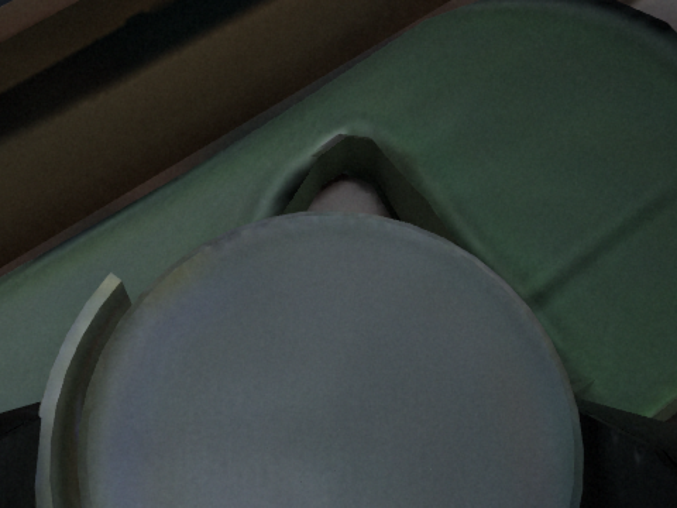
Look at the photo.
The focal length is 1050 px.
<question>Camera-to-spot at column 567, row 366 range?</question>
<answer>~6 in</answer>
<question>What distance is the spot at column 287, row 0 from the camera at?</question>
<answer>~7 in</answer>
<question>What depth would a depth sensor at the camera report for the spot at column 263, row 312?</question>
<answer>~4 in</answer>
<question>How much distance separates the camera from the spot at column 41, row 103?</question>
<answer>~6 in</answer>
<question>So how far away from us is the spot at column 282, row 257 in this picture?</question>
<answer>~4 in</answer>
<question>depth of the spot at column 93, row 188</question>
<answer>~7 in</answer>
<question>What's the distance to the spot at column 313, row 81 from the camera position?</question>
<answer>~7 in</answer>
